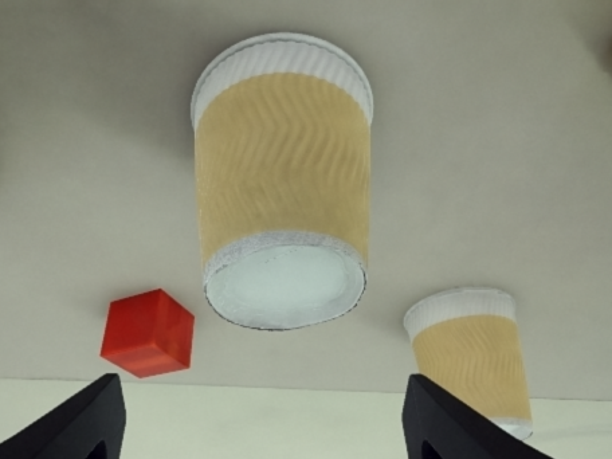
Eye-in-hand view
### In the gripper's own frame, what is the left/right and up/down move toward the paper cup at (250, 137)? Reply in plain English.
To face the paper cup at (250, 137) head-on, the hand should translate 0 cm to the left and 4 cm up.

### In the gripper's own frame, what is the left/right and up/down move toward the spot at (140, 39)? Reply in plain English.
To face the spot at (140, 39) head-on, the hand should translate 4 cm to the left and 7 cm up.

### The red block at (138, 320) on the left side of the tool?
yes

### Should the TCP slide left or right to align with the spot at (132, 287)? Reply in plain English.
Horizontally, the spot at (132, 287) is offset from the gripper to the left.

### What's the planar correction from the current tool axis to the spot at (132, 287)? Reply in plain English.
The alignment correction needed for the spot at (132, 287) in the gripper's own frame is 8 cm to the left and 7 cm down.

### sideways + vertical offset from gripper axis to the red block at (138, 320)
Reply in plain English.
The sideways and vertical offset from the gripper's axis to the red block at (138, 320) is 8 cm to the left and 9 cm down.

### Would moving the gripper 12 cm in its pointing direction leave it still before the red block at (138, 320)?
yes

